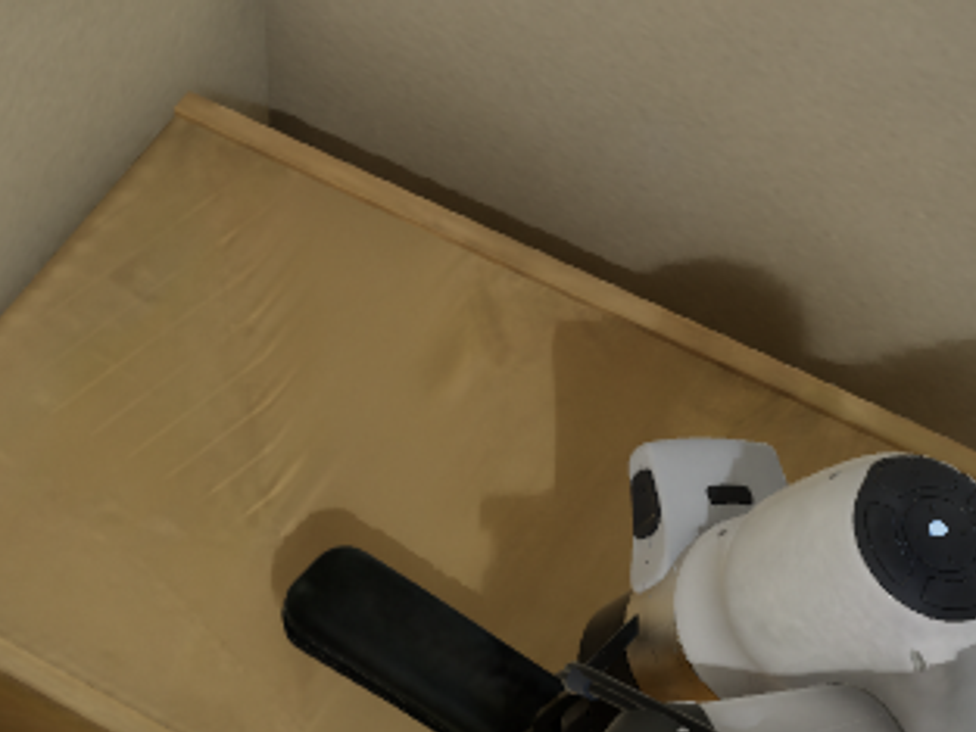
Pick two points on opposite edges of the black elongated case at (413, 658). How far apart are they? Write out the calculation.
True size ≈ 5.6 cm
Edge pixels: (387, 700), (448, 604)
Size in pixels = √((448 − 387)² + (700 − 604)²) = 114 px
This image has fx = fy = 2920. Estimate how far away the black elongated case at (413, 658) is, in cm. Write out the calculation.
Depth = focal length × true size ÷ size in pixels = 2920 × 5.6 ÷ 114 = 143.4 cm
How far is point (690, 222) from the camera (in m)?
1.738
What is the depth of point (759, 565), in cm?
113.5
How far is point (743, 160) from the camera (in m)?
1.669
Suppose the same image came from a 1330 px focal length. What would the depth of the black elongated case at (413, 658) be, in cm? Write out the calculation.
Depth = focal length × true size ÷ size in pixels = 1330 × 5.6 ÷ 114 = 65.3 cm
